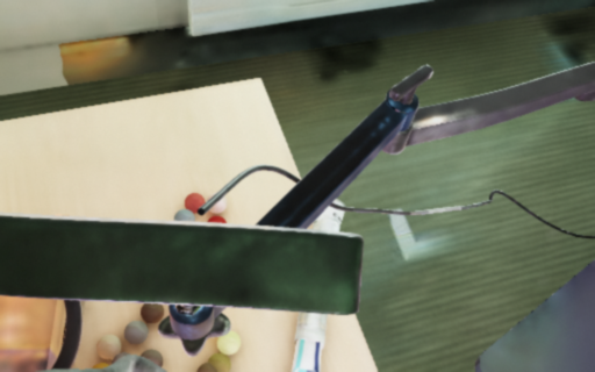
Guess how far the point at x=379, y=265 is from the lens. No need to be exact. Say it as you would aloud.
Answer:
Sixty-five inches
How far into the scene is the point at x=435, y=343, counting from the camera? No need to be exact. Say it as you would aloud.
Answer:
Sixty-one inches
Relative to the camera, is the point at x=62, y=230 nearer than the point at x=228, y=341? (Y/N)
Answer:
Y
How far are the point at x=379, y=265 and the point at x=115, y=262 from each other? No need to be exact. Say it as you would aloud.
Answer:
Fifty-seven inches
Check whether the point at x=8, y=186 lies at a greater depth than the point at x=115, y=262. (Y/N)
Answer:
Y
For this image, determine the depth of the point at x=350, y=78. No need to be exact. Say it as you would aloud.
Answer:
Eighty inches
